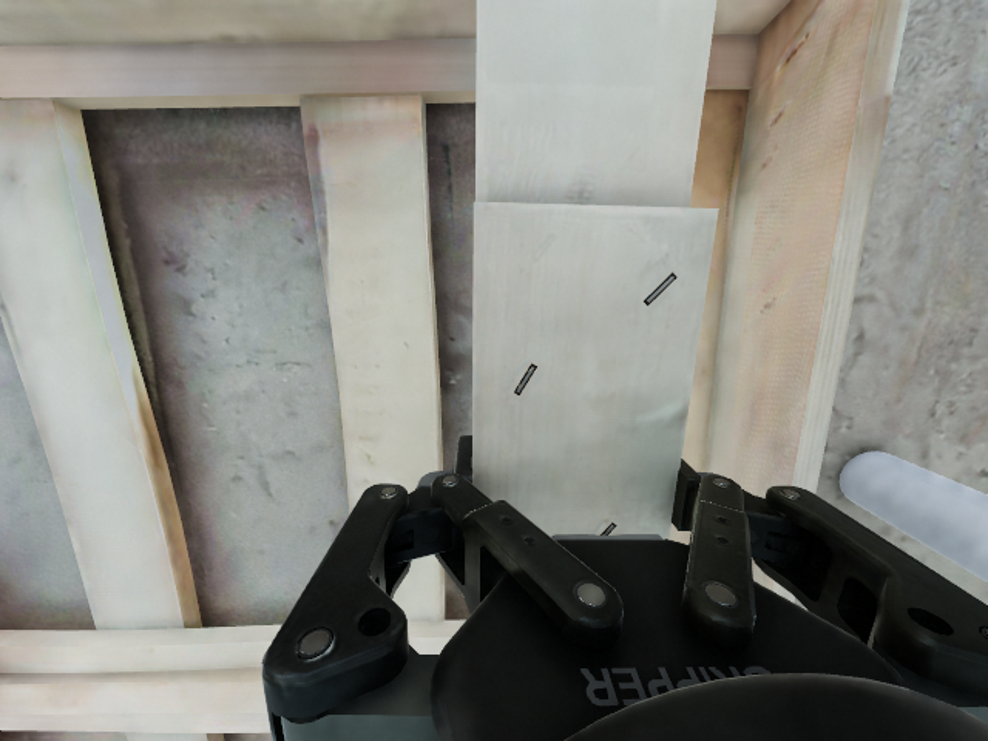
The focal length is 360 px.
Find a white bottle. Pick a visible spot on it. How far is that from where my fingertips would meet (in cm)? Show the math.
Where the fingertips would meet: pixel (555, 447), depth ~ 17.1 cm
White bottle: pixel (954, 510), depth ~ 25.9 cm
Forward = object depth - fingertip depth = 25.9 - 17.1 = 8.8 cm
Right of the fingertips ~ 30.4 cm
Down from the fingertips ~ 6.5 cm
Total distance = sqrt(forward**2 + right**2 + down**2) = sqrt(8.8**2 + 30.4**2 + 6.5**2) = 32.3 cm
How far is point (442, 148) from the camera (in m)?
0.286
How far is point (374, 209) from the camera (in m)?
0.260
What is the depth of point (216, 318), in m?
0.319
